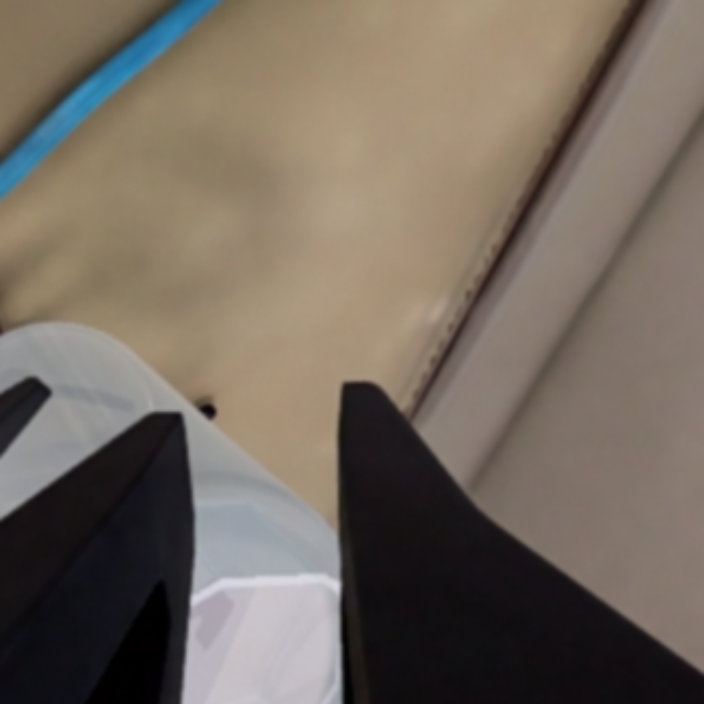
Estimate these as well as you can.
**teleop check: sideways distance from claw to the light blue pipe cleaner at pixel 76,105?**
Best guess: 6.8 cm left.

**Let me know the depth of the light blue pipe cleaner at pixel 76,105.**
Looks like 31.6 cm.

